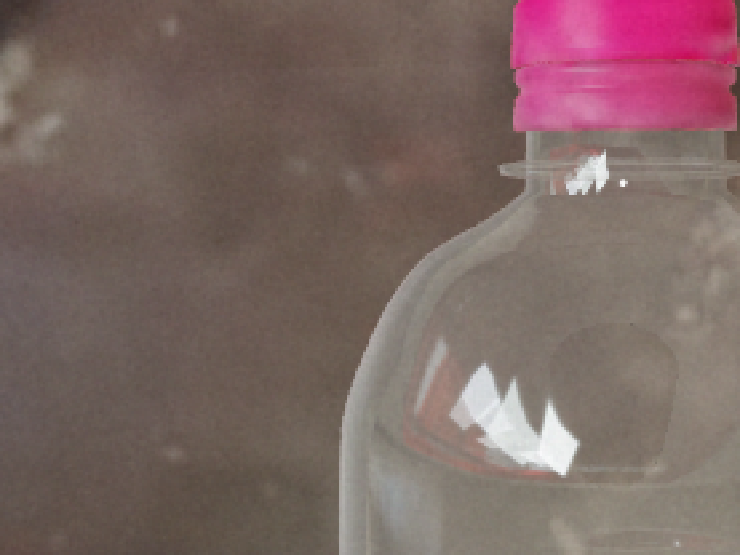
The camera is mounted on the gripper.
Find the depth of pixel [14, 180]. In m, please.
0.191 m.
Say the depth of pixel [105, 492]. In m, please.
0.198 m.
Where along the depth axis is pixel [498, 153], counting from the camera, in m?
0.179 m.
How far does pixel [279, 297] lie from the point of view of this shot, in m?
0.189 m.
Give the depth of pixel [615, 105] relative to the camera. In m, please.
0.132 m.
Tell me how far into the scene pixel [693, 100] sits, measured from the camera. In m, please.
0.132 m.
